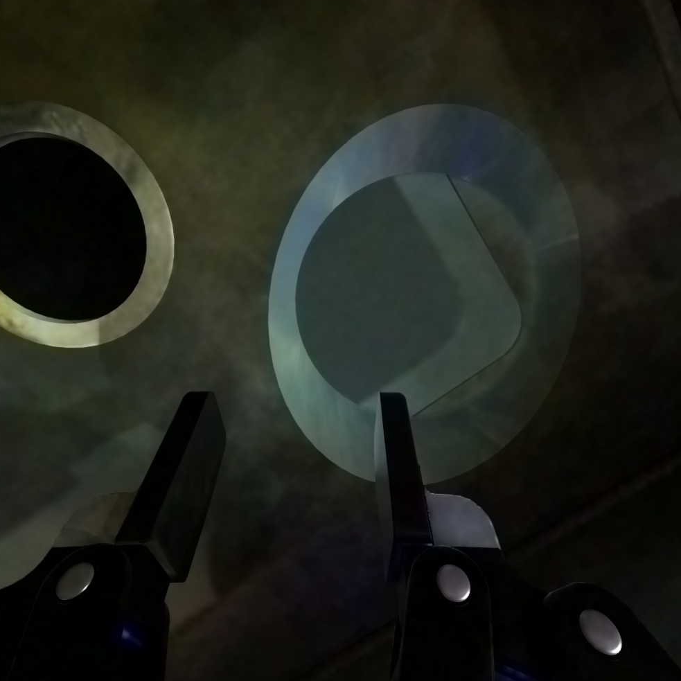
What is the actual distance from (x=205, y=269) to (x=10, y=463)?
5.69 inches

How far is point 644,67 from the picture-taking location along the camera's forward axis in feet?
0.490

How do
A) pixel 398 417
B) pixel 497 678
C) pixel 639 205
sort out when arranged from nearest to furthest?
pixel 497 678 → pixel 398 417 → pixel 639 205

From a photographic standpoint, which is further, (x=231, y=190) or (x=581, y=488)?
(x=581, y=488)

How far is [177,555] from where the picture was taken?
6.8 centimetres

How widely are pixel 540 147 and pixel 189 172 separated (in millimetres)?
156

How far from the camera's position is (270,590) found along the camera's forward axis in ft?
0.653

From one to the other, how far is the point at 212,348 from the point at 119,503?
0.107 m

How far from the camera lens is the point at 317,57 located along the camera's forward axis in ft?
0.469

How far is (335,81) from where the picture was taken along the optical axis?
0.145 m

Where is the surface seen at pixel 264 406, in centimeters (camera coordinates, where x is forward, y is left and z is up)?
(17.5, 3.9, -3.4)

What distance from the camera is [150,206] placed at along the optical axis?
0.152 m

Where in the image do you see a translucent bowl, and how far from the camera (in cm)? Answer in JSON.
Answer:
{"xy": [429, 294], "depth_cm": 16.7}

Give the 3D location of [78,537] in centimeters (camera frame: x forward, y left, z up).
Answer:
(6.1, 4.7, -3.6)

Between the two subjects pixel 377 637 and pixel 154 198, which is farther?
pixel 377 637

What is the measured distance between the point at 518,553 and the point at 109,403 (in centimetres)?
24.1

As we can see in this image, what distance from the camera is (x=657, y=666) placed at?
4.3 centimetres

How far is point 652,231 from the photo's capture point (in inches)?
6.51
